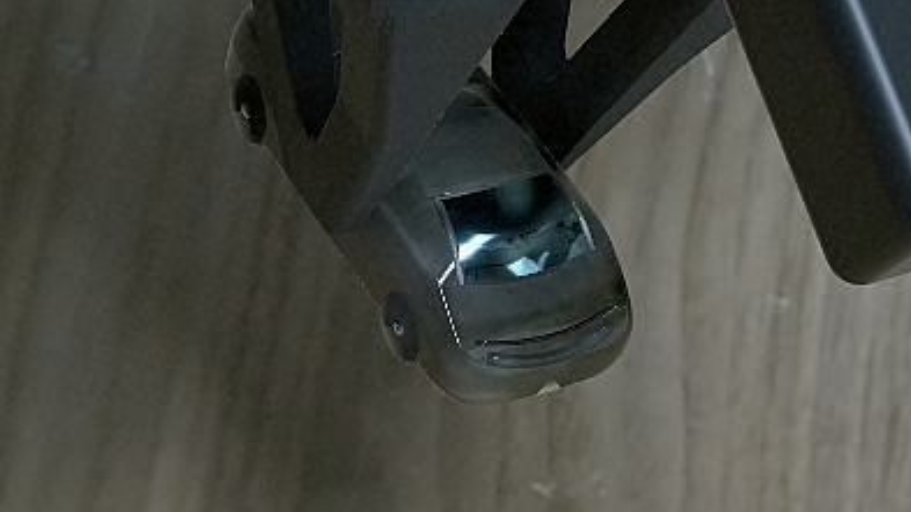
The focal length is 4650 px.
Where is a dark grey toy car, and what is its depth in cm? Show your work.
Position in the image: (499, 256)
Edge pixels: (385, 335), (579, 190)
Size in the image = √((579 − 385)² + (335 − 190)²) = 242 px
Real size ≈ 3.3 cm
Depth = focal length × real size / size in the image = 4650 × 3.3 / 242 = 63.4 cm
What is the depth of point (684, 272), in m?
0.755
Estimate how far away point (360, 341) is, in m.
0.726
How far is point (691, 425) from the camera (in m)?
0.731
